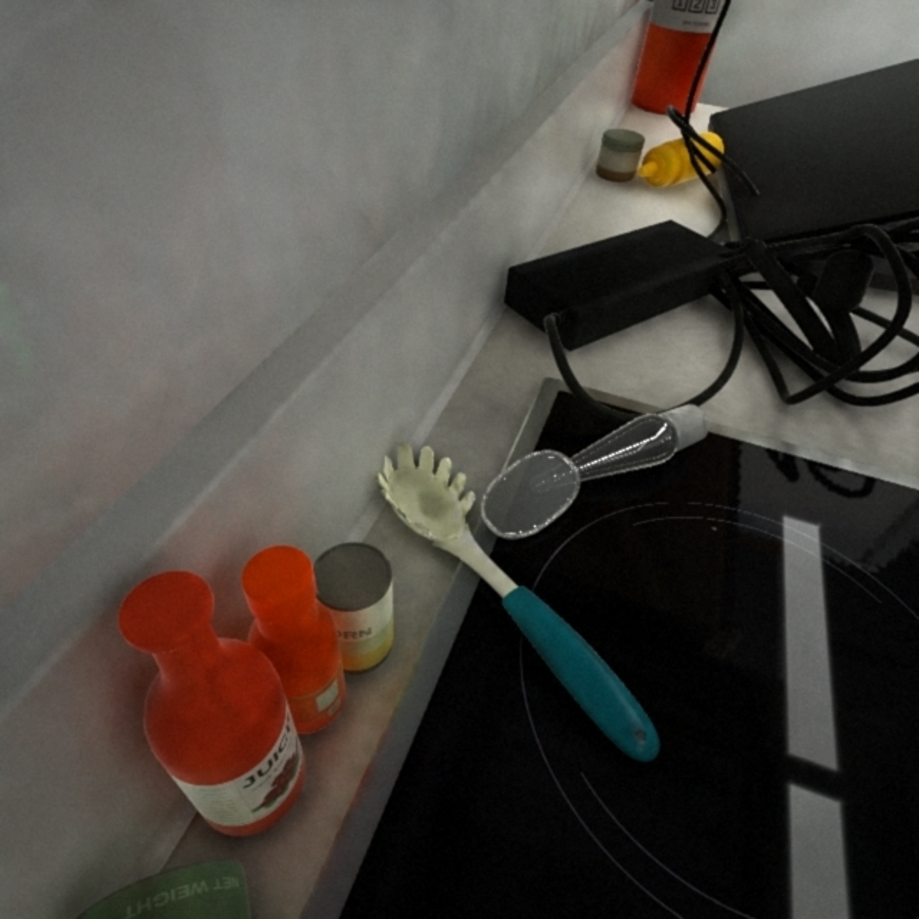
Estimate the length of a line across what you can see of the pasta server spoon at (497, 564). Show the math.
Actual size ≈ 15.9 cm
Edge pixels: (397, 459), (656, 732)
Size in pixels = √((656 - 397)² + (732 - 459)²) = 376 px
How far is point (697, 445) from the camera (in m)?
0.325
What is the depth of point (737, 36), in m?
0.805
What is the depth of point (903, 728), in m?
0.223
